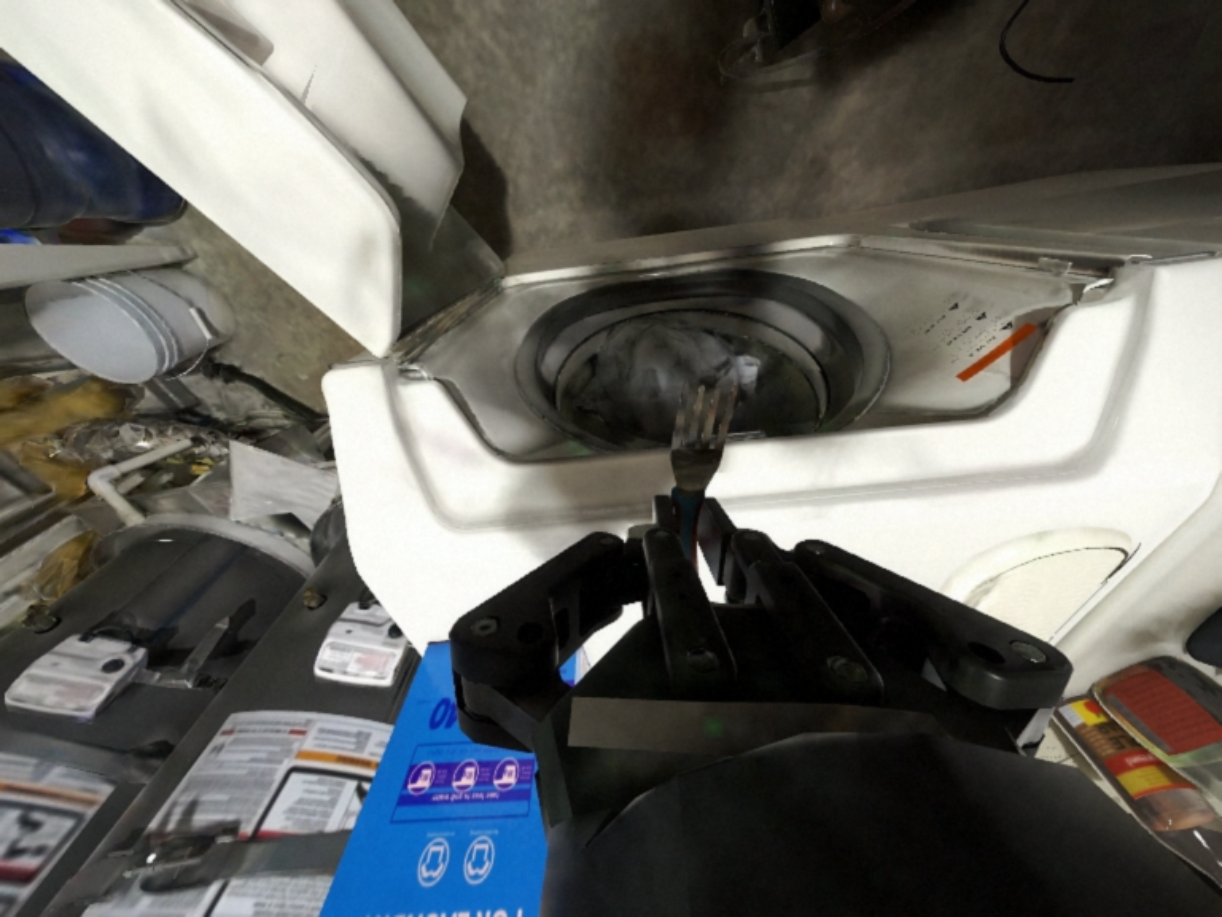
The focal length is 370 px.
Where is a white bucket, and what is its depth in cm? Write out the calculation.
Position in the image: (75, 317)
Opposite edges: (123, 272), (137, 383)
Size in the image = √((137 - 123)² + (383 - 272)²) = 112 px
Actual size ≈ 25.9 cm
Distance from the camera = focal length · actual size / size in the image = 370 · 25.9 / 112 = 85.6 cm
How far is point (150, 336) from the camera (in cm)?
86.8
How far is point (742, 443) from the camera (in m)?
0.31
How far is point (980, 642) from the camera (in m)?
0.08
